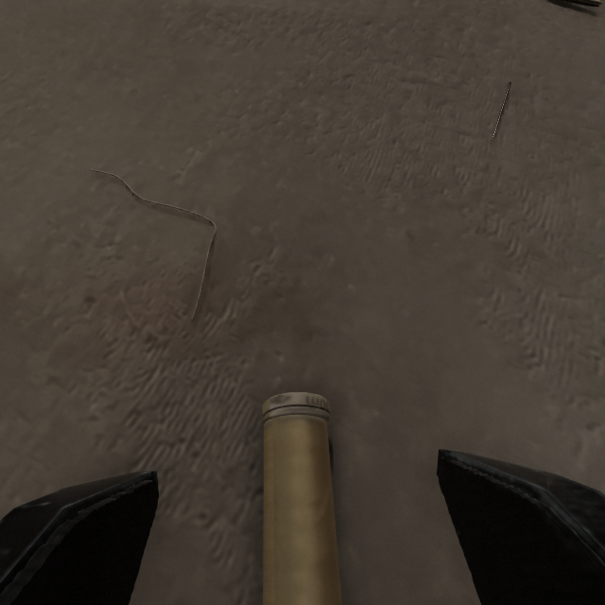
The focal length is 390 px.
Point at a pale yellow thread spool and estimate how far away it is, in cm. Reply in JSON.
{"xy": [292, 504], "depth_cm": 8.4}
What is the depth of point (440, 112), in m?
0.171
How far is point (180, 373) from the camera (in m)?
0.119
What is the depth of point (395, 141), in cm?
16.6
